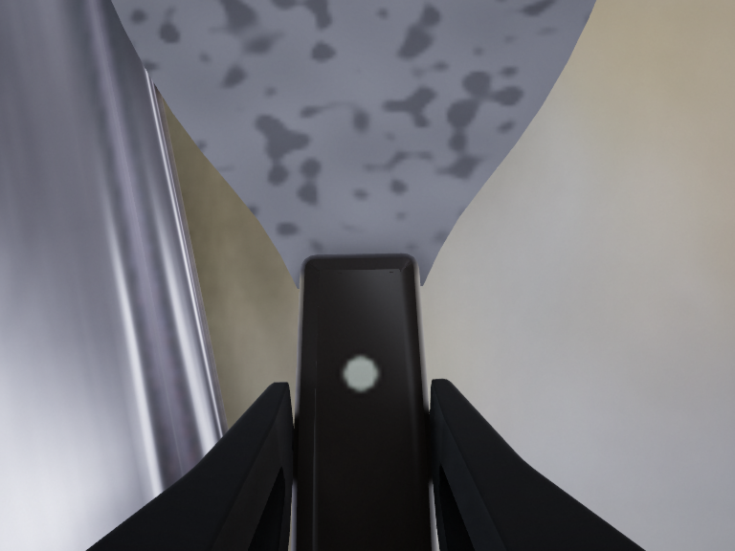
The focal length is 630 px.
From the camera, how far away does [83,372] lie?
0.176m

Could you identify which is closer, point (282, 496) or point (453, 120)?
point (282, 496)

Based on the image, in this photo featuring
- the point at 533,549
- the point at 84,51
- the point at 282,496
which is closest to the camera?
the point at 533,549

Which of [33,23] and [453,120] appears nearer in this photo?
[453,120]

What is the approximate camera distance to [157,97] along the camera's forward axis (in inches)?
6.60

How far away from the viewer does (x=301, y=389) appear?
113 millimetres

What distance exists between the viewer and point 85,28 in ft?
0.610

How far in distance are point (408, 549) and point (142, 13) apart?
0.114m

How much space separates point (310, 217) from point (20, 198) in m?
0.107

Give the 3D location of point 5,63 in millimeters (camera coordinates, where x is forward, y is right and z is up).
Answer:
(186, -106, 62)

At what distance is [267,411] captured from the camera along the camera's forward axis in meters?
0.096

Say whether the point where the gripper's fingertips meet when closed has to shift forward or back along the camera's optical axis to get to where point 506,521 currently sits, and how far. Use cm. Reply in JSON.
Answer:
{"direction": "back", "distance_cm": 5.0}

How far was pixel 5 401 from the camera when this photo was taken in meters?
0.175

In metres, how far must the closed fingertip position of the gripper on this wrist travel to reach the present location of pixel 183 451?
0.068

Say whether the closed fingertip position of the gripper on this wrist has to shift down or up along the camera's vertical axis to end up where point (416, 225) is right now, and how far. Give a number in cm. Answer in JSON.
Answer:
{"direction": "up", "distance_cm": 3.4}

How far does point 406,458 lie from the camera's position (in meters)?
0.110

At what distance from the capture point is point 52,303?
0.178 meters

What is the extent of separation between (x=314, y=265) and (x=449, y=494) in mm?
45

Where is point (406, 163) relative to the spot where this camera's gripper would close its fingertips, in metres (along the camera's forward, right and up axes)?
(0.009, 0.009, 0.046)

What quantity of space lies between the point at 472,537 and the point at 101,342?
133mm

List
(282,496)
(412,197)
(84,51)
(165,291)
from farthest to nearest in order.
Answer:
1. (84,51)
2. (165,291)
3. (412,197)
4. (282,496)

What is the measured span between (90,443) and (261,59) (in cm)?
11.5

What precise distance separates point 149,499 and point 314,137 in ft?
0.366

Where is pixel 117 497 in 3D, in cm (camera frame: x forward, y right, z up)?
(17.2, -6.8, -6.1)

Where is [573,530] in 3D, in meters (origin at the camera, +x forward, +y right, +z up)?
(0.063, 0.021, -0.025)

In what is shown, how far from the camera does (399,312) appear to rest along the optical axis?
0.372ft

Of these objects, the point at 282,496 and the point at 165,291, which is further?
the point at 165,291
